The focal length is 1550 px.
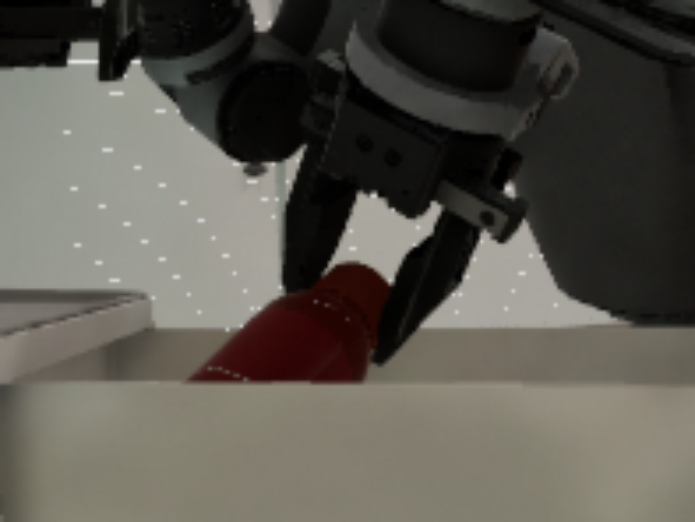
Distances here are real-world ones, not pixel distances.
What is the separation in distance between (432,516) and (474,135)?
11.9 cm

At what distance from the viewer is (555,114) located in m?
0.75

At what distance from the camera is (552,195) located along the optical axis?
788mm

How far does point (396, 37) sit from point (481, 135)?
42 millimetres

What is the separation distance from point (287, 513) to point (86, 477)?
62mm

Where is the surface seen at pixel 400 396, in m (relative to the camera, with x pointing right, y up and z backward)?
(0.015, -0.039, -0.449)

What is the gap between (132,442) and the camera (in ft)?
1.51

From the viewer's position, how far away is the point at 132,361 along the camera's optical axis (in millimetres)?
623

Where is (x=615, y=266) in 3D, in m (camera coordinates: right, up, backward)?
(0.131, -0.002, -0.761)

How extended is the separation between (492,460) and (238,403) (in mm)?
75

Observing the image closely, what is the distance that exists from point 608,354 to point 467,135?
14.9 cm

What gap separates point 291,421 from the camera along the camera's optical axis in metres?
0.45

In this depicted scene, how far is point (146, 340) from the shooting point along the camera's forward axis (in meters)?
0.62

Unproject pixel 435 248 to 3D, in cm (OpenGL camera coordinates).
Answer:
(2.9, 0.4, -51.1)

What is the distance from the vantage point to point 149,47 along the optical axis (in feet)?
2.79

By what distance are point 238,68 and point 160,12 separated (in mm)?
61

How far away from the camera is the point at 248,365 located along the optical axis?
489 mm

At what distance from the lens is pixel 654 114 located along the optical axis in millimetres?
699
